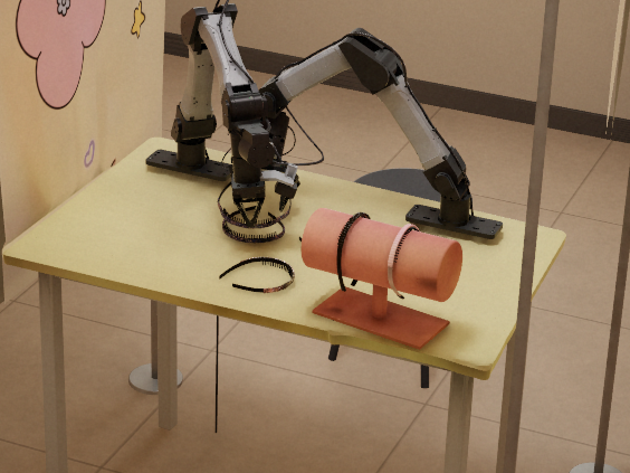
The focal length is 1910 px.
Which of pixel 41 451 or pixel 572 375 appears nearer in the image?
pixel 41 451

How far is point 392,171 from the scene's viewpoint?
494.9cm

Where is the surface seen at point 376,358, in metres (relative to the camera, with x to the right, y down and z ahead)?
(0.163, 0.320, 5.006)

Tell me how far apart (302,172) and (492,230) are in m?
0.508

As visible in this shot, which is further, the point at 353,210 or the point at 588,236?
the point at 588,236

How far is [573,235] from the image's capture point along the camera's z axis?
18.600ft

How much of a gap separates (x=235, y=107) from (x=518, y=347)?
0.809 metres

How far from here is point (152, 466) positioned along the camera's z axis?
4531 mm

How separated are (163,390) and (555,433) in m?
0.973

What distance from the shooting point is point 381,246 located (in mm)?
3578

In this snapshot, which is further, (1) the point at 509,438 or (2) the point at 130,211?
(2) the point at 130,211

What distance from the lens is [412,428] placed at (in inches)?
185.49

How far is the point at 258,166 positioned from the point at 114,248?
14.62 inches

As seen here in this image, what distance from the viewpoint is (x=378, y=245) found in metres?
3.581

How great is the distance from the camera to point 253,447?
461.5 centimetres

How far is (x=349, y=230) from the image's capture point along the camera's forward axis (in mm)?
3614

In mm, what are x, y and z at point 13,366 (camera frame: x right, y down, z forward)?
(-776, 334, 4915)

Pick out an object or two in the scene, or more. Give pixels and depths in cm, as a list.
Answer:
- black headband (344,230): 360.4 cm
- light pink headband (390,262): 355.8 cm
- pink headband display stand (363,314): 369.8 cm
- beaded headband (265,290): 376.9 cm
